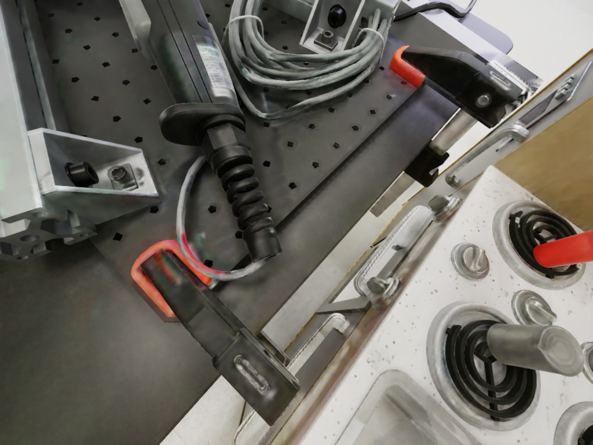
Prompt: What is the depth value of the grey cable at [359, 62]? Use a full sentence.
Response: The distance from the camera to the grey cable at [359, 62] is 19.5 centimeters.

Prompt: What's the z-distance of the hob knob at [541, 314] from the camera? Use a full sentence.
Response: The depth at the hob knob at [541, 314] is 30.7 centimeters.

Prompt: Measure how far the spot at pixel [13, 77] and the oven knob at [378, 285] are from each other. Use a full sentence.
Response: The distance from the spot at pixel [13, 77] to the oven knob at [378, 285] is 38.6 centimeters.

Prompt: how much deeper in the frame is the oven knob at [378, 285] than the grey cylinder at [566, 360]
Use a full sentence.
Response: The oven knob at [378, 285] is farther from the camera than the grey cylinder at [566, 360] by 12.5 centimeters.

